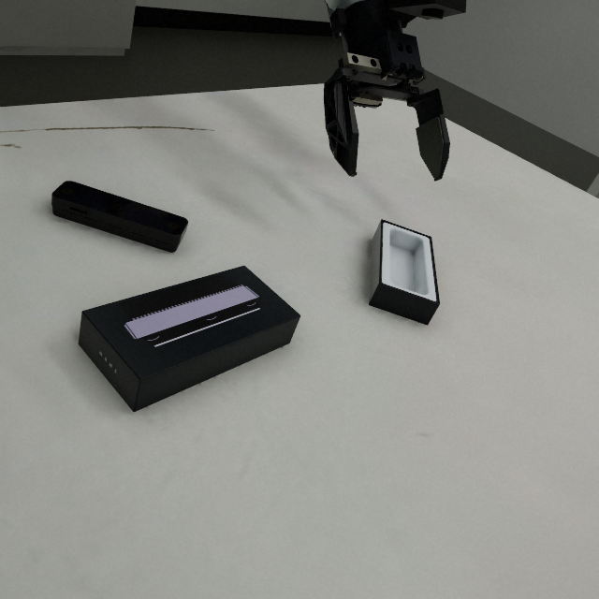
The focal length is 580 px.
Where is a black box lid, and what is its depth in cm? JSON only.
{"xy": [205, 346], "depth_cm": 29.6}
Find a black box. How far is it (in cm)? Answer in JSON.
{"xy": [393, 258], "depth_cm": 47.9}
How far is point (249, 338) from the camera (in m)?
0.314
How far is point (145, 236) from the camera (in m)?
0.384
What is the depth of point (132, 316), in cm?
29.6
